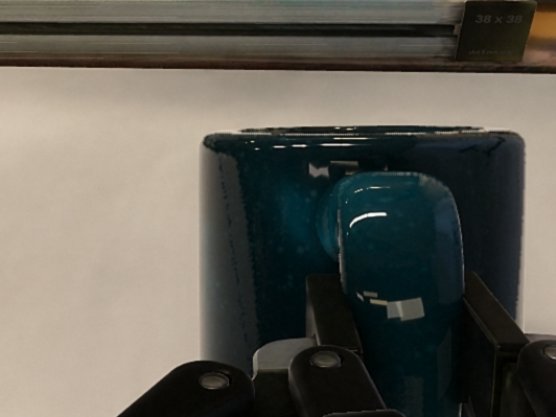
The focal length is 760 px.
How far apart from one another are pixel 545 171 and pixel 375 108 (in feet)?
0.307

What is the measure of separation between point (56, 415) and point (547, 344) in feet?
0.658

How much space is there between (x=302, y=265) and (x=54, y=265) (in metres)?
0.175

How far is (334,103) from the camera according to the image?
418mm

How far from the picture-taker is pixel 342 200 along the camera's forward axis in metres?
0.160

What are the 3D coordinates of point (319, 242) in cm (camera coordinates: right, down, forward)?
(1.0, 0.8, 18.6)

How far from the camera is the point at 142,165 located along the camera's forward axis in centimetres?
37.8

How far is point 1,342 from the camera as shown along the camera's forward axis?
29.7cm

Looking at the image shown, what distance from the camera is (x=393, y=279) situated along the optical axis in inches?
5.92

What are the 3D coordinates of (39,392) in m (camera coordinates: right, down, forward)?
(-0.091, 0.070, 0.281)

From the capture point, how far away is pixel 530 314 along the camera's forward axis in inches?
12.35

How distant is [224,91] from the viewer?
0.426 m

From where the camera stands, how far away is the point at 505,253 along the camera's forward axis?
199 millimetres

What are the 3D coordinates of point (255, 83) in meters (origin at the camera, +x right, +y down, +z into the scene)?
(-0.013, -0.072, 0.432)

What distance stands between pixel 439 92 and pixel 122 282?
21.2 cm

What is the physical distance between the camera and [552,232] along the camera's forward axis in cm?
34.8

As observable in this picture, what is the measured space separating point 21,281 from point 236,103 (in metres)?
0.158
